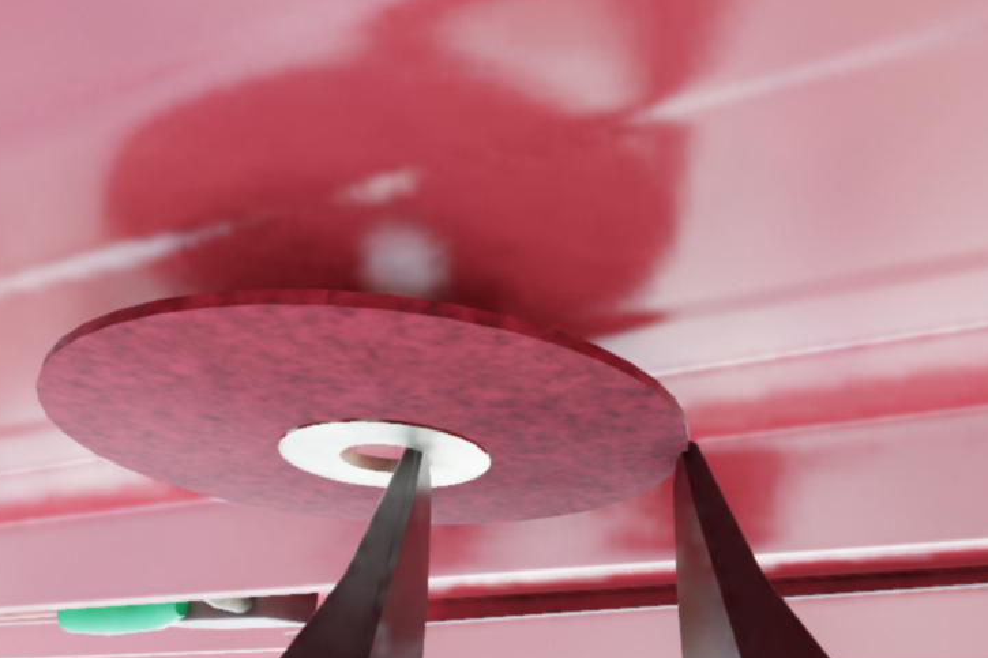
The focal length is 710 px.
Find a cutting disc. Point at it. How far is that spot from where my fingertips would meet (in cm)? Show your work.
Where the fingertips would meet: pixel (559, 465), depth: about 12.7 cm
Cutting disc: pixel (519, 450), depth: about 12.1 cm
Ahead = object depth - fingertip depth = 12.1 - 12.7 = -0.6 cm
Right of the fingertips: about -0.7 cm
Down from the fingertips: about -0.3 cm
Straight-line distance = sqrt(ahead^2 + right^2 + down^2) = sqrt((-0.6)^2 + (-0.7)^2 + (-0.3)^2) = 1.0 cm
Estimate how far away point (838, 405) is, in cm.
16.3
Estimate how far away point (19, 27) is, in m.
0.07
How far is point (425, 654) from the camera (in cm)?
36.4
